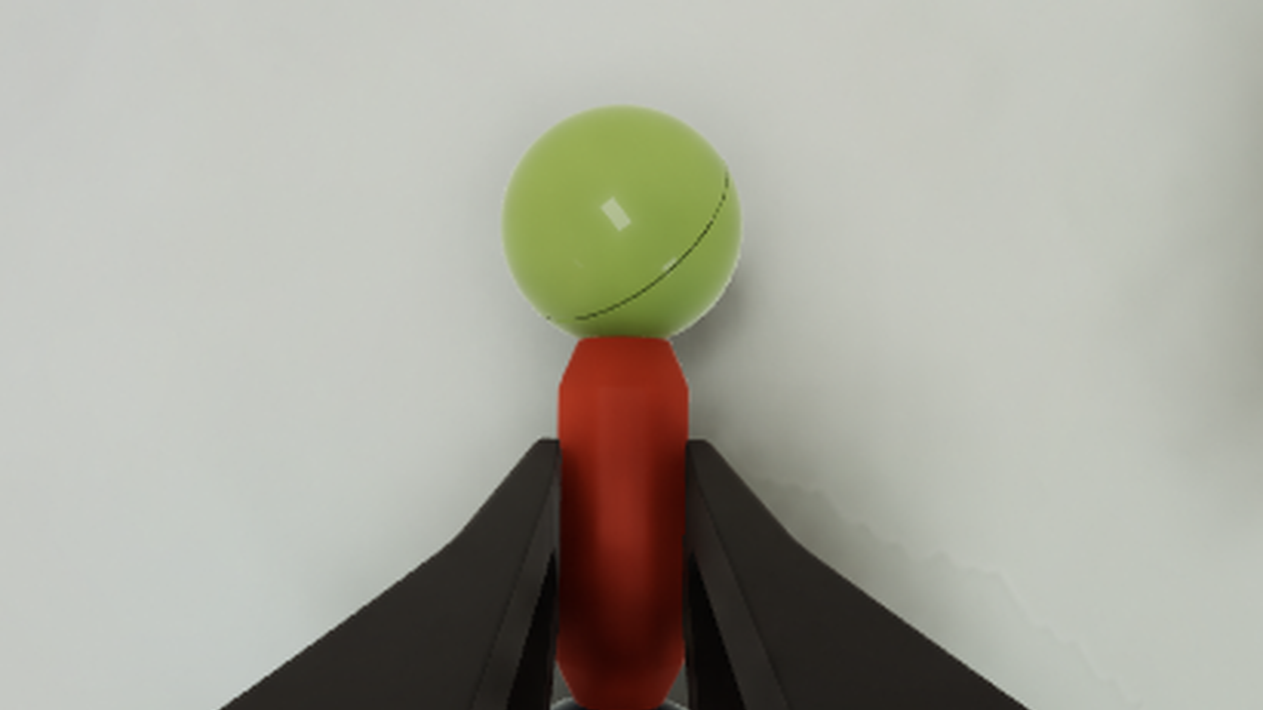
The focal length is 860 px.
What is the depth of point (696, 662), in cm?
9.5
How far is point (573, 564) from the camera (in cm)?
10.8
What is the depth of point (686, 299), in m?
0.112
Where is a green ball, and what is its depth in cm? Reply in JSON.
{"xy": [597, 222], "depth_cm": 10.6}
